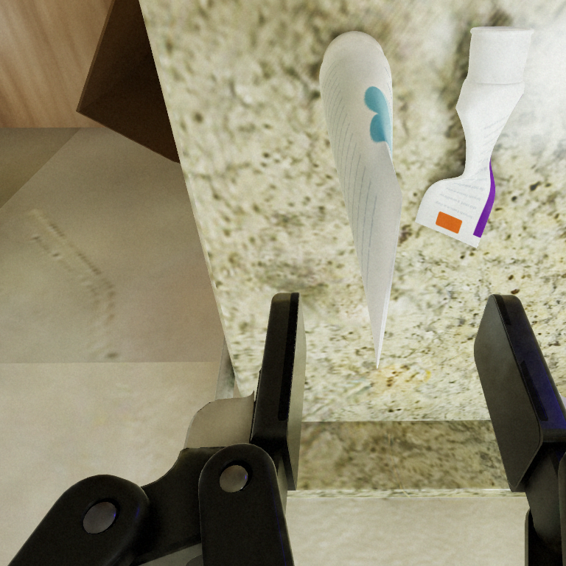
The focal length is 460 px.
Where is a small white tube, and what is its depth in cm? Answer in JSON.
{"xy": [491, 63], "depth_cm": 23.5}
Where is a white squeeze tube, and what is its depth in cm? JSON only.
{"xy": [346, 116], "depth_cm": 16.7}
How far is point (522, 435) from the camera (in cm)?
8.7
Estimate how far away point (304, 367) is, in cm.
11.1
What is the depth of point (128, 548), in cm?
6.5
